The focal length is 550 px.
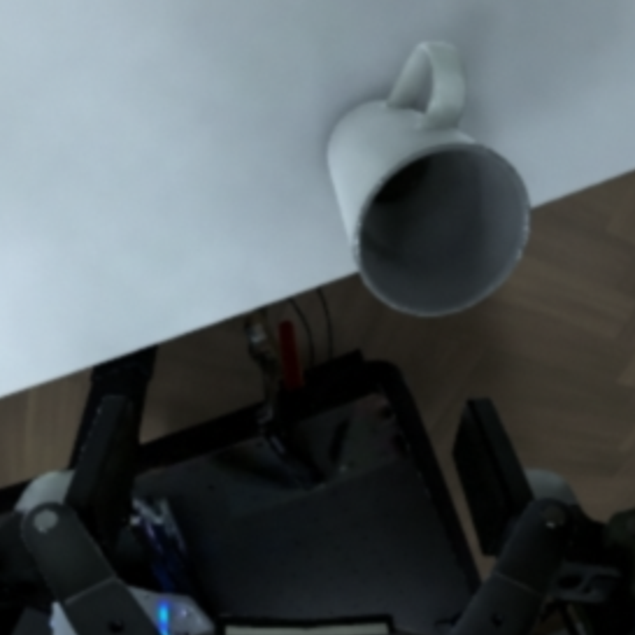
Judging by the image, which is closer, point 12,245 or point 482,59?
point 482,59

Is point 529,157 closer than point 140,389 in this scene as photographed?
Yes

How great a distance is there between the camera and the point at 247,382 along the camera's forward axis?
4.560 ft

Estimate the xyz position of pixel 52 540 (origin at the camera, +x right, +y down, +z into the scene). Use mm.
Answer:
(-49, 43, 89)

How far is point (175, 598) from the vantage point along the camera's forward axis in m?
0.487

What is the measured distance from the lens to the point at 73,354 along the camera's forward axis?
39.6 cm

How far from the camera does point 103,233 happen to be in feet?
1.132

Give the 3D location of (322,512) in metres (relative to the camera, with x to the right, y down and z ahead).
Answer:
(0.006, 0.180, 0.484)

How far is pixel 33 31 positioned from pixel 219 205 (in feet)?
0.541

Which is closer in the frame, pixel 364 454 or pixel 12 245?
pixel 12 245

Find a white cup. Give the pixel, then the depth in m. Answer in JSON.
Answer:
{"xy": [468, 233], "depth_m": 0.284}

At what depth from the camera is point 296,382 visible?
52.4cm

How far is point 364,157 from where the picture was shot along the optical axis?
24.6 centimetres

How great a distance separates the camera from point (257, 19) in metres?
0.284

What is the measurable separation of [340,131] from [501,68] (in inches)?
4.75

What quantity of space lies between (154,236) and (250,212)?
66mm

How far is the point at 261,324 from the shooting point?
0.464 m

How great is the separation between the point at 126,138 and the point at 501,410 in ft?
4.922
